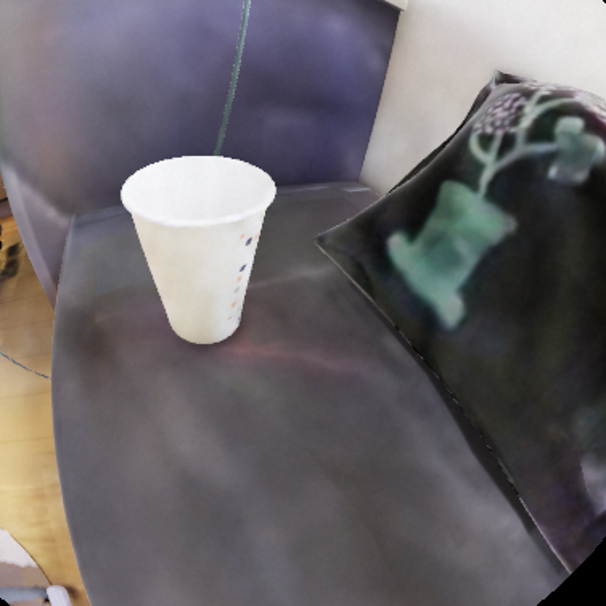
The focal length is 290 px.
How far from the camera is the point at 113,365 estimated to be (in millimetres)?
190

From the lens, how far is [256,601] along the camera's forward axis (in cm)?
10.4

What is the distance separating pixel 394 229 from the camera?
0.229m

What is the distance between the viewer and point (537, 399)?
130 millimetres

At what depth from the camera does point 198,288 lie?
0.534 feet

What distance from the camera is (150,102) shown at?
279 mm

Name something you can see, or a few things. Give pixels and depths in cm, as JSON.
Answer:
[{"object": "paper cup", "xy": [179, 203], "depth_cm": 18.8}]

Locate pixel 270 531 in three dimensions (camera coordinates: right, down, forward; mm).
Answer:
(-15, 136, 137)

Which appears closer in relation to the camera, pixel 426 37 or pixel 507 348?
pixel 507 348

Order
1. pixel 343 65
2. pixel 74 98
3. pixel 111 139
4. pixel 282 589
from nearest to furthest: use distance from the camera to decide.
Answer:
pixel 282 589 → pixel 74 98 → pixel 111 139 → pixel 343 65

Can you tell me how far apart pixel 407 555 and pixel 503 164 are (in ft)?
0.930

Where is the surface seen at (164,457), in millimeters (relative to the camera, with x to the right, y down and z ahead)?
(-84, 101, 155)

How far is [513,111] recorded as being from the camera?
0.164 m

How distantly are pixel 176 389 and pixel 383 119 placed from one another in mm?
539

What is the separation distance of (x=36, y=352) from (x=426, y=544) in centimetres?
100.4

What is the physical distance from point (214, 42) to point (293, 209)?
0.266 metres

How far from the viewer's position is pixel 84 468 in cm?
13.7

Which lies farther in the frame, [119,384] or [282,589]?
[119,384]
